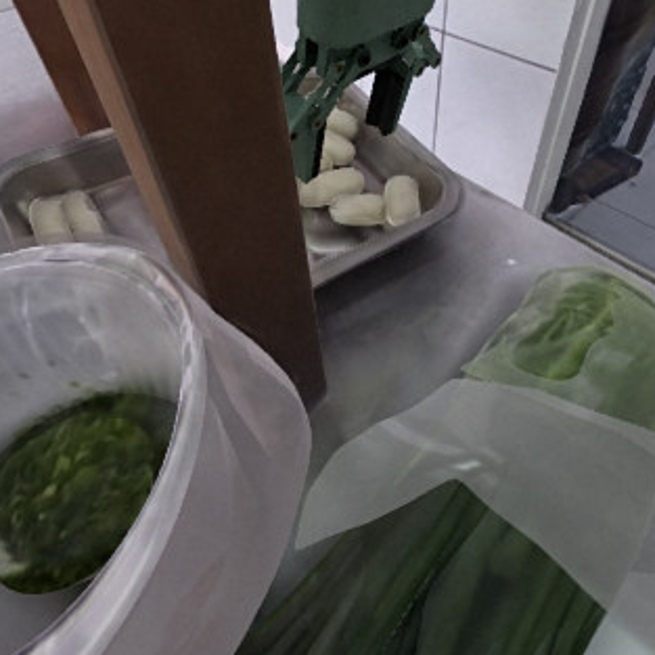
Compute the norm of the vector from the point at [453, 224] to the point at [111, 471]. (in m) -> around 0.292 metres
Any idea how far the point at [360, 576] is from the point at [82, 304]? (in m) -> around 0.156 metres
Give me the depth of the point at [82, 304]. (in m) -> around 0.220 metres
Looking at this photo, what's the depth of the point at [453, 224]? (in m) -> around 0.397 metres
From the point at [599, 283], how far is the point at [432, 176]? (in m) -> around 0.152 metres
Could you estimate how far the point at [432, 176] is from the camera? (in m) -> around 0.385 metres
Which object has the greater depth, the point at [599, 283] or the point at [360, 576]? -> the point at [599, 283]
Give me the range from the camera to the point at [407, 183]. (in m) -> around 0.386 metres
